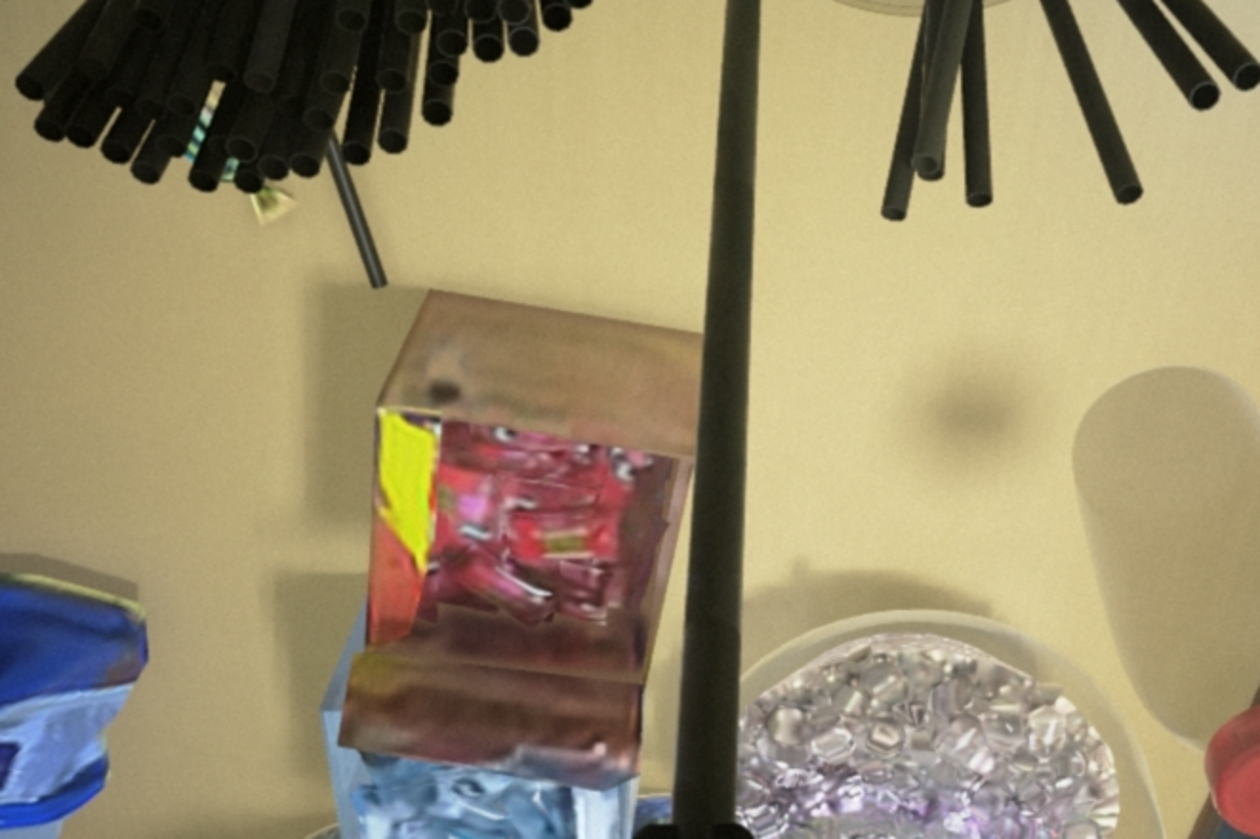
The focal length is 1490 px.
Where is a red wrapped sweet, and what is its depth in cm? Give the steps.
Location: (467, 565)
Opposite edges: (459, 558), (547, 615)
Span in pixels = sqrt((547 - 459)^2 + (615 - 558)^2) = 105 px
Actual span: about 3.8 cm
Distance from the camera = focal length * actual span / span in pixels = 1490 * 3.8 / 105 = 53.9 cm
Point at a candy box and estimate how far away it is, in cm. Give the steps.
Location: (467, 683)
Opposite edges: (479, 769), (555, 309)
Span in pixels = sqrt((555 - 479)^2 + (769 - 309)^2) = 466 px
Actual span: about 15.7 cm
Distance from the camera = focal length * actual span / span in pixels = 1490 * 15.7 / 466 = 50.2 cm
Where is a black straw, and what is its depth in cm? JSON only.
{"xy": [732, 225], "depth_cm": 19.7}
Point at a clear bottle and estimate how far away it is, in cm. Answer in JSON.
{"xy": [1163, 508], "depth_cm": 45.8}
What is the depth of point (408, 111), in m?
0.285
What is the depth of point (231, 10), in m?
0.293
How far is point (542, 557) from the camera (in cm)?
51.9
